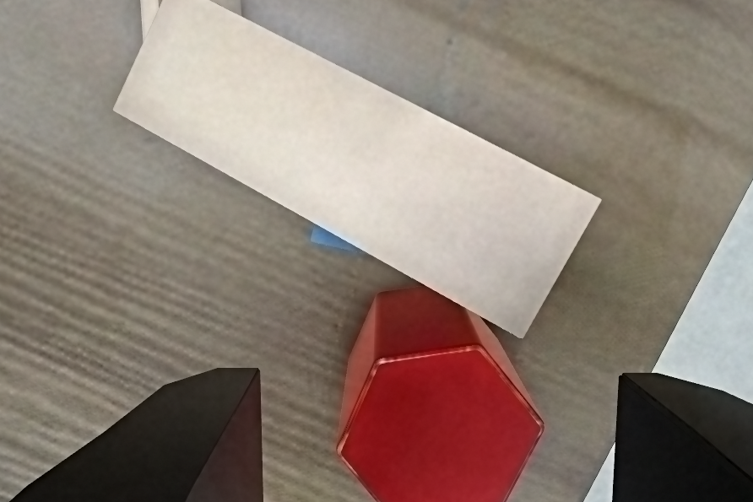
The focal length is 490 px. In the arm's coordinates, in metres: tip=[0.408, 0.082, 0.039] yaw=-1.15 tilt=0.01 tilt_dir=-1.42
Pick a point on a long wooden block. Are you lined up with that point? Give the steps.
Long wooden block: pixel (229, 112)
Going straight down, the gripper lands at: (424, 367)
Error right in the picture ≈ -0.038 m
Error up in the picture ≈ 0.050 m
Picture right, in the arm's axes = (cos(yaw), sin(yaw)) = (cos(-1.15), sin(-1.15)) = (0.408, -0.913)
Picture up, in the arm's axes = (-sin(yaw), cos(yaw)) = (0.913, 0.408)
Move = error right × picture right + error up × picture up = -0.038 × (0.408, -0.913) + 0.050 × (0.913, 0.408) = (0.030, 0.055) m
Target = tip + move = (0.408, 0.082) + (0.030, 0.055) = (0.438, 0.137) m
Distance to move = √(0.030² + 0.055²) = 0.063 m
Lined up (within 0.02 m)? 0.063 ≥ 0.02, so no
